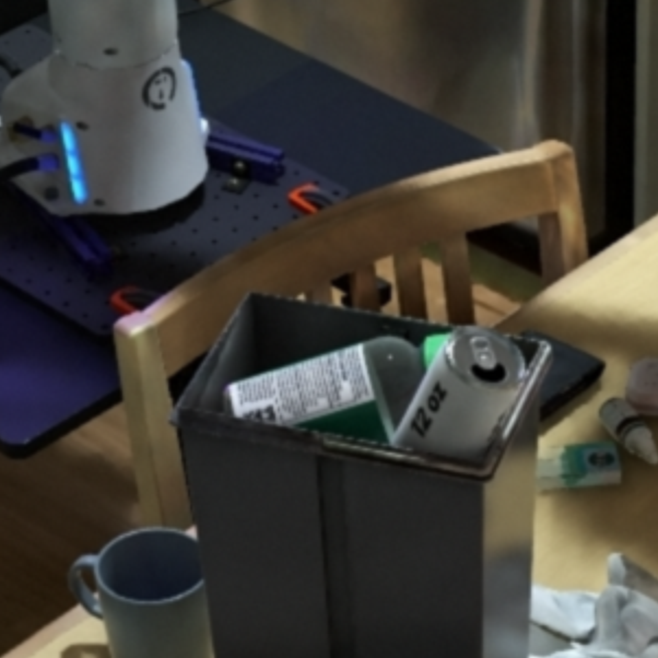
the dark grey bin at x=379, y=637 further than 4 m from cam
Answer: nope
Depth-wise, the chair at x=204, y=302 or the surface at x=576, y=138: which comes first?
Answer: chair at x=204, y=302
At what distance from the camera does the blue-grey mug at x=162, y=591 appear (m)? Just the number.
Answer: 2.60
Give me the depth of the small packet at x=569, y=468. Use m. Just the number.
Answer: 2.73
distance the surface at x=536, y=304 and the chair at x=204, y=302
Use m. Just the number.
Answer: 0.31
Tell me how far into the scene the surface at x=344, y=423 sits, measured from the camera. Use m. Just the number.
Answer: 2.25
